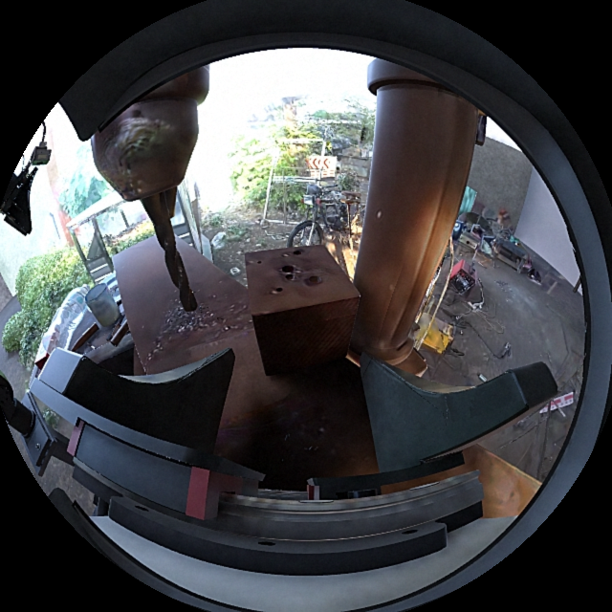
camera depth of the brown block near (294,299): 0.125 m
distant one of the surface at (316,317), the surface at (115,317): the surface at (115,317)
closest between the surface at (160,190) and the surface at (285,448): the surface at (160,190)
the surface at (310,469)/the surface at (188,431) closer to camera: the surface at (188,431)
